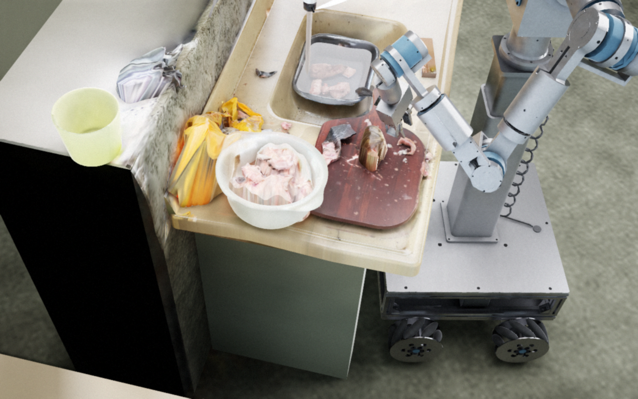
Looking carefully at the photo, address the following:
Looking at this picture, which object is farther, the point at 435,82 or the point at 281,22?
the point at 281,22

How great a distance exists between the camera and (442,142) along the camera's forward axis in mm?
1465

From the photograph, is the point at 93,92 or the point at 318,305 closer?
the point at 93,92

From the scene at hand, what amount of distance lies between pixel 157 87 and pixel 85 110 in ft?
0.577

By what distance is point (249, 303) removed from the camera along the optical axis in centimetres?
218.7

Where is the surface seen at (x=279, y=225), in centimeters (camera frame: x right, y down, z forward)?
(-8.9, 6.0, 167.1)

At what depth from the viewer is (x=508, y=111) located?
147.7cm

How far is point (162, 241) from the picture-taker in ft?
5.599

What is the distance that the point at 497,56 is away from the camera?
1.895 m

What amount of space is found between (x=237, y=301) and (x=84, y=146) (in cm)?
89.1

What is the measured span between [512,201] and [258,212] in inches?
47.54

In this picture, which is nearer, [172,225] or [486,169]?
[486,169]

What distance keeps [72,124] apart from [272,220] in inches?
18.69

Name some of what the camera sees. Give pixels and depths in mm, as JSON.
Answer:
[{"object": "orange plastic bag", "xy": [185, 182], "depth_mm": 1701}, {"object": "white colander", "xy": [253, 216], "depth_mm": 1656}, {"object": "yellow-green tub", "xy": [75, 110], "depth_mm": 1501}]

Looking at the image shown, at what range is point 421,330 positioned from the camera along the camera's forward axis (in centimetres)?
241.4

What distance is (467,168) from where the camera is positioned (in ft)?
4.919

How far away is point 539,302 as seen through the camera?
8.118ft

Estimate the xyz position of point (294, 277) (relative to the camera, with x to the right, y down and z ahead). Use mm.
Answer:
(-67, 216, 2020)
